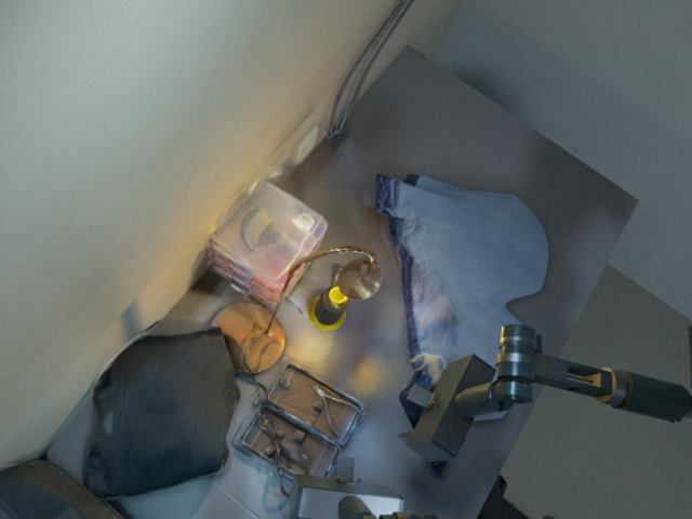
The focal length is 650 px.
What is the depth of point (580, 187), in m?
1.49
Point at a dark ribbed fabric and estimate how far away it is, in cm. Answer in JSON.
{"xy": [199, 394], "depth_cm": 105.9}
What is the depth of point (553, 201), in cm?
145.8
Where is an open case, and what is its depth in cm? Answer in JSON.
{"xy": [302, 430], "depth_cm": 113.3}
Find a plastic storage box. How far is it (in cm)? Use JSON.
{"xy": [269, 252], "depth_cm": 112.3}
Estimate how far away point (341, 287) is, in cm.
99.7
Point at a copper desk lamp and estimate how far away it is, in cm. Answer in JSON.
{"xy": [358, 273], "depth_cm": 99.4}
